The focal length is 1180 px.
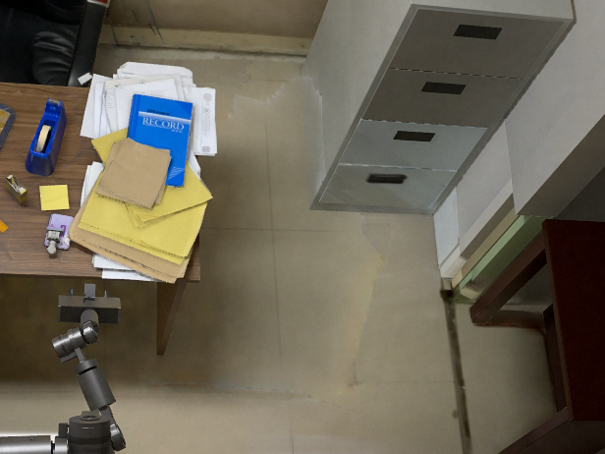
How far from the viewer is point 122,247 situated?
129.53 inches

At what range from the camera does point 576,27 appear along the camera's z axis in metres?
3.283

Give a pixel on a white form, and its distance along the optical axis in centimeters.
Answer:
(111, 109), 346.8 centimeters

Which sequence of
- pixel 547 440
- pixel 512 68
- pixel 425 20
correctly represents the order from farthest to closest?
pixel 547 440 → pixel 512 68 → pixel 425 20

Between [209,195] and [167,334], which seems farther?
[167,334]

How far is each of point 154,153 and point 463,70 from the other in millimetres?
940

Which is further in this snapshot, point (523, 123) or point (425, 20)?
point (523, 123)

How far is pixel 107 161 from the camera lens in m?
3.368

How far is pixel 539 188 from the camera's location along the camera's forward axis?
11.411ft

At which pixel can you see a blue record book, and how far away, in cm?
[168, 123], 347.4 cm

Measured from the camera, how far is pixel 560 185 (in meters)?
3.465

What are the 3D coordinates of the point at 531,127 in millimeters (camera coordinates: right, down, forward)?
(697, -303, 3560)

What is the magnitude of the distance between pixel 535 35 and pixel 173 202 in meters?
1.135

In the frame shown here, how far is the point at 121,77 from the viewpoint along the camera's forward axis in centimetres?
352.7

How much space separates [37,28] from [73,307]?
1.370m

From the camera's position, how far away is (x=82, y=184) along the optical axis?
338.6 centimetres

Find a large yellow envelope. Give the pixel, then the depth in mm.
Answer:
(177, 198), 3378 mm

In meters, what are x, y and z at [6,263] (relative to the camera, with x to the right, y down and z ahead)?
(-0.810, 0.101, 3.242)

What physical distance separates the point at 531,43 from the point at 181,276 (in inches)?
47.22

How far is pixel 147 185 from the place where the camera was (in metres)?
3.361
